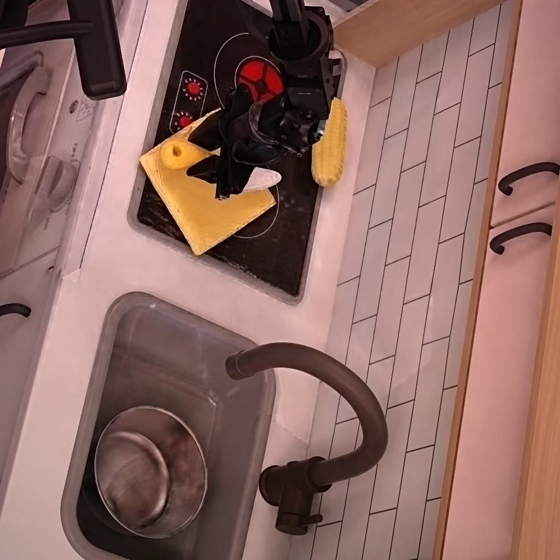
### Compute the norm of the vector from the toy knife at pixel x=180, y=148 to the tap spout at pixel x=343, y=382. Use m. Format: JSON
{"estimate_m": 0.29}

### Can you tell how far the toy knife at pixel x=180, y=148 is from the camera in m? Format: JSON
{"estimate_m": 1.65}

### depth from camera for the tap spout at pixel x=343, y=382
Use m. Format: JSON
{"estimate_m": 1.50}

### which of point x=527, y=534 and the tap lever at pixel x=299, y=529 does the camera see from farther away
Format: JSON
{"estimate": "tap lever at pixel x=299, y=529"}

